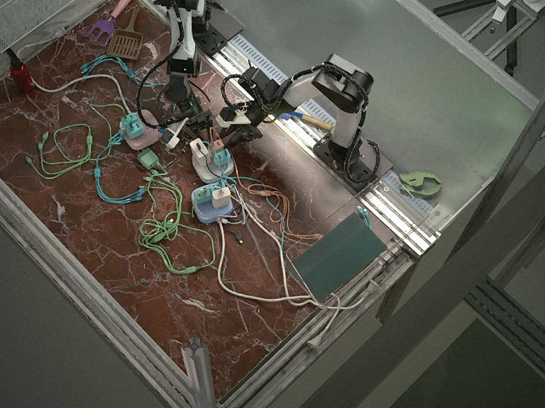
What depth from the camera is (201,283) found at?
2.387 meters

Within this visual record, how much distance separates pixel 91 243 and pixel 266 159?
527mm

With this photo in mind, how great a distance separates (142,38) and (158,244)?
637mm

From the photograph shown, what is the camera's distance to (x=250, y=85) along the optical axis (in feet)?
7.730

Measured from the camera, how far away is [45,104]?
101.86 inches

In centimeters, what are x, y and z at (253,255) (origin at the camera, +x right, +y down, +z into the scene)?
(-5.0, 13.6, 242.4)

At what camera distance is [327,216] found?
2.475 m

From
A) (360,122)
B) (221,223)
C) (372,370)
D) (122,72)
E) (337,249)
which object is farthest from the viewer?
(122,72)

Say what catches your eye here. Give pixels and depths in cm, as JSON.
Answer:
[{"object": "brown litter scoop", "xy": [137, 36], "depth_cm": 267.6}, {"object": "red spray bottle", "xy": [20, 77], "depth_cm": 251.2}, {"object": "purple hand fork", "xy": [108, 23], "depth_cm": 269.8}, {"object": "dark teal rectangular panel", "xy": [326, 268], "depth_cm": 204.4}, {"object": "green clamp", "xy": [411, 178], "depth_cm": 250.8}, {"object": "green charging cable", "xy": [89, 138], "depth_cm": 253.3}]

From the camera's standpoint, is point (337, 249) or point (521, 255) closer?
point (337, 249)

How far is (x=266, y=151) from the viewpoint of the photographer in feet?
8.362

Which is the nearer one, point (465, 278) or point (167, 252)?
point (465, 278)

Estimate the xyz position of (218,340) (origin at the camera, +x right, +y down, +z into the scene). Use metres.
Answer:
(-0.138, 0.347, 2.328)

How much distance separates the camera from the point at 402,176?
2509 mm

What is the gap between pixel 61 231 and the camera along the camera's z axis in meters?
2.432

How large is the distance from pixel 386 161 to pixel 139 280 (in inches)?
29.44

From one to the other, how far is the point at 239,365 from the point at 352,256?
46.1cm

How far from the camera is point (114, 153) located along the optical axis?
2.532 m
